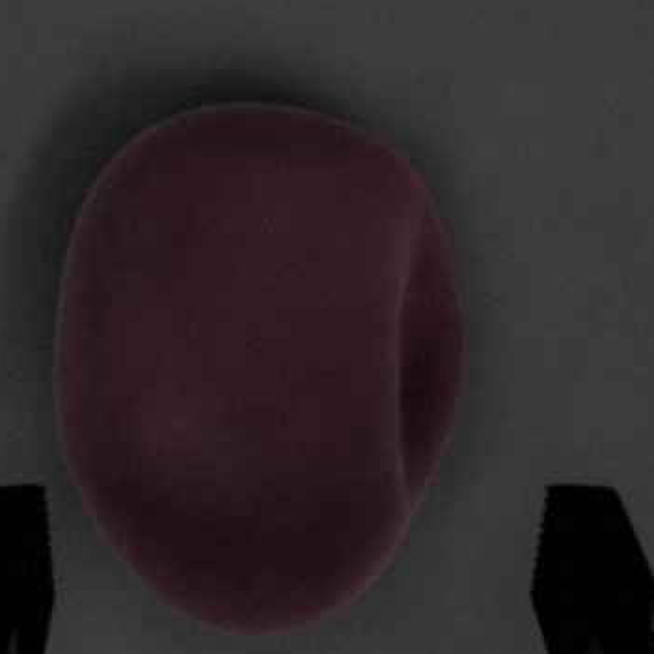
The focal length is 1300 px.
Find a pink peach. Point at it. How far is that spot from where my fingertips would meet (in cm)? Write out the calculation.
Where the fingertips would meet: pixel (296, 560), depth ~ 15.4 cm
Pink peach: pixel (189, 271), depth ~ 16.1 cm
Forward = object depth - fingertip depth = 16.1 - 15.4 = 0.7 cm
Right of the fingertips ~ -1.3 cm
Down from the fingertips ~ -3.4 cm
Total distance = sqrt(forward**2 + right**2 + down**2) = sqrt(0.7**2 + (-1.3)**2 + (-3.4)**2) = 3.7 cm
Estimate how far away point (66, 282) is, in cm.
17.8
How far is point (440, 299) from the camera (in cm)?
18.6
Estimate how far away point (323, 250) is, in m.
0.165
